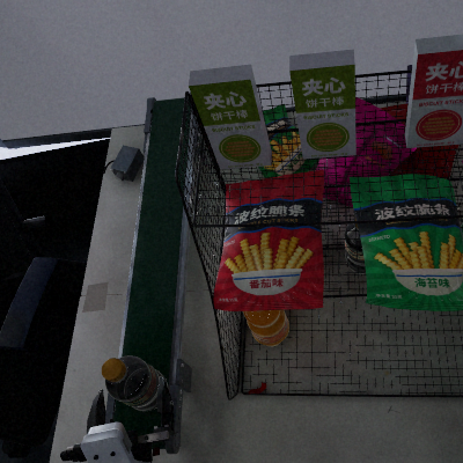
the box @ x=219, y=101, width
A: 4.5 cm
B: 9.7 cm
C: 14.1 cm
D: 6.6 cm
D
